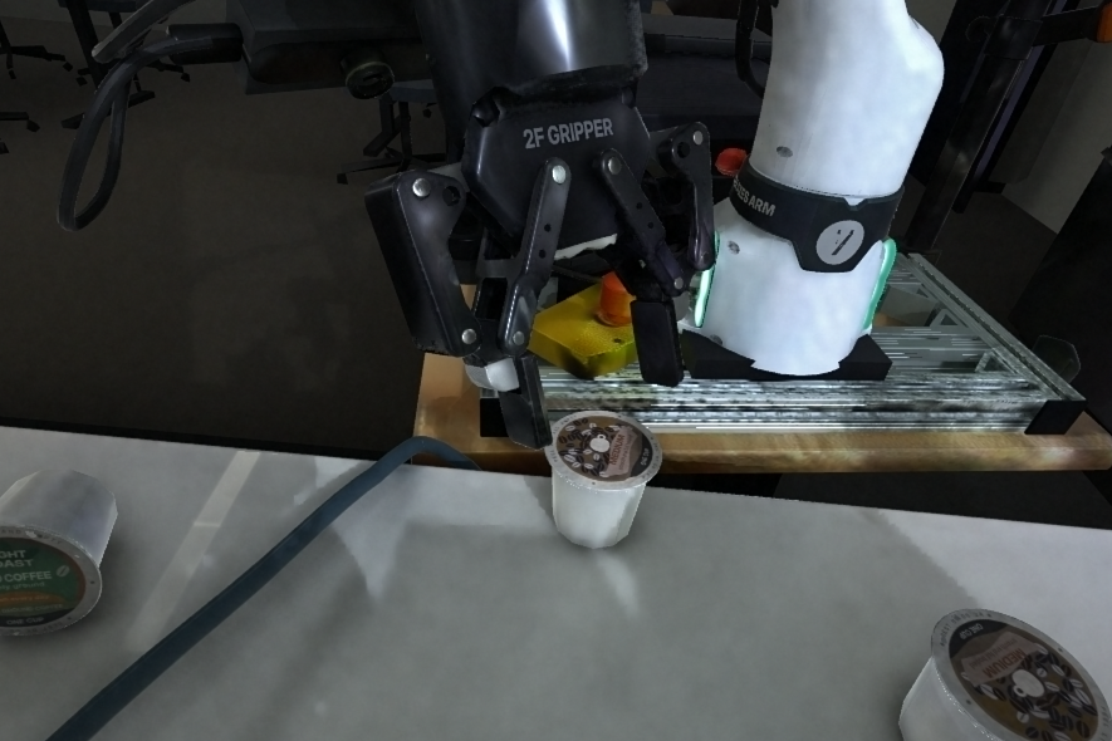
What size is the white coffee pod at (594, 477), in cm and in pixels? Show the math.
Physical size ≈ 6.1 cm
Endpoints: (573, 542), (616, 413)
Size in the image = √((616 - 573)² + (542 - 413)²) = 136 px
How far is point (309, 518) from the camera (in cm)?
25.0
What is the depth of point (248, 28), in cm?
22.0
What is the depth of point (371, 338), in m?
1.959
